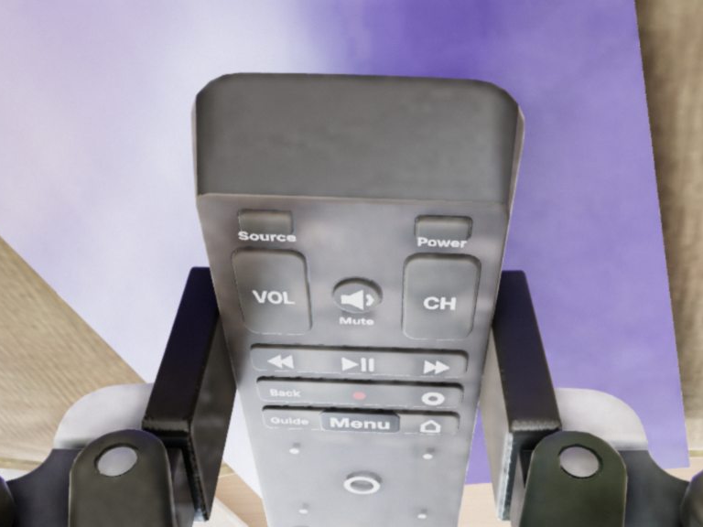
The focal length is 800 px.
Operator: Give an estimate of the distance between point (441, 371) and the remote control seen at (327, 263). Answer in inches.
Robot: approx 1.2 inches
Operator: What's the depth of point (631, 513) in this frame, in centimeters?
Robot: 9.8 centimeters or so.
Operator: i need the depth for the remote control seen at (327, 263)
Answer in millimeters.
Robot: Its depth is about 115 millimeters.
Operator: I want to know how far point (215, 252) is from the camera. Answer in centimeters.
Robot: 11.5 centimeters.
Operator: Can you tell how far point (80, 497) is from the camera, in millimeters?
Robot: It's about 97 millimeters away.
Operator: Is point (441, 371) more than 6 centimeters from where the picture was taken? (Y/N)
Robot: Y
